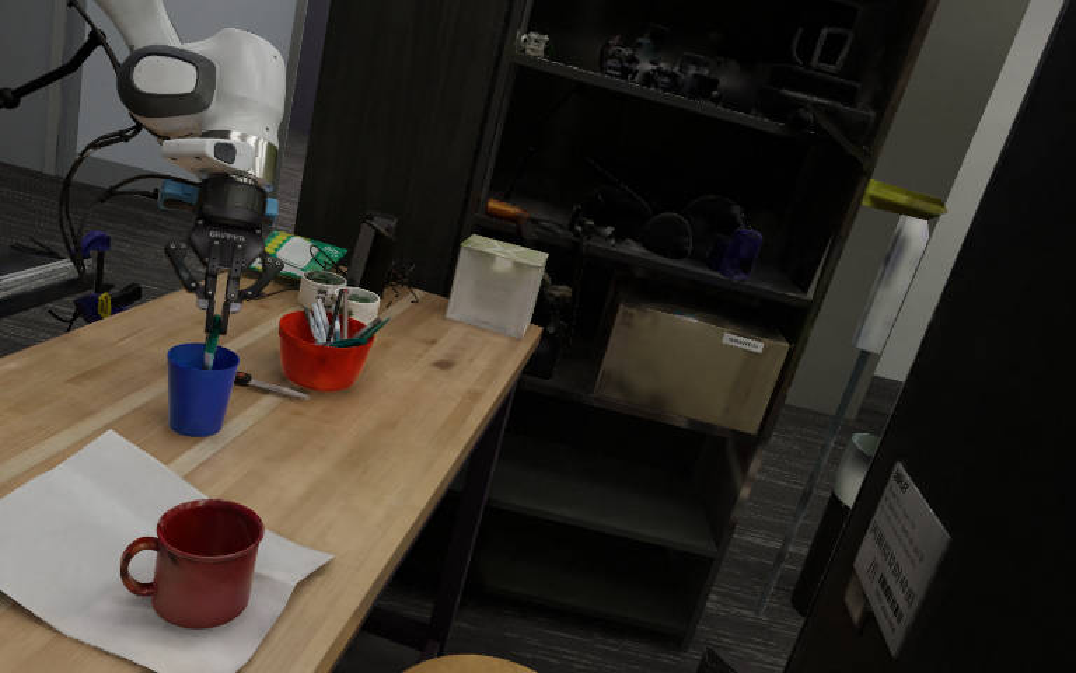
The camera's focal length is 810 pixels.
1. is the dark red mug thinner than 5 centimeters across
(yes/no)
no
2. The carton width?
51 centimeters
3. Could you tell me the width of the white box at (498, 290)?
17 centimeters
